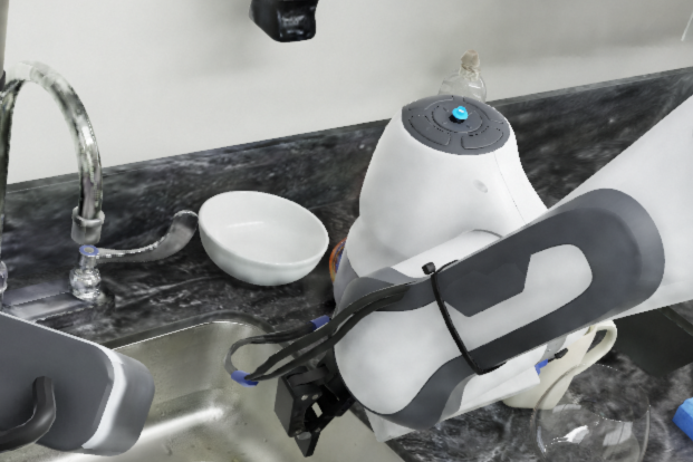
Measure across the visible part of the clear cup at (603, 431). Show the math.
Real size: about 11.7 cm
Endpoints: (539, 399), (646, 453)
Apparent size = sqrt((646 - 539)^2 + (453 - 399)^2) = 120 px
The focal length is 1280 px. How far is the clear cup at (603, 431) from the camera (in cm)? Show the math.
Distance from the camera = focal length * real size / apparent size = 1280 * 11.7 / 120 = 124.8 cm
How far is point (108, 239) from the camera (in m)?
1.32
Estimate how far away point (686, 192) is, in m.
0.61
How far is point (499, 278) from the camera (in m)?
0.68
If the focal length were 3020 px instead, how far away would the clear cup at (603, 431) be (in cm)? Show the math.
Distance from the camera = focal length * real size / apparent size = 3020 * 11.7 / 120 = 294.4 cm
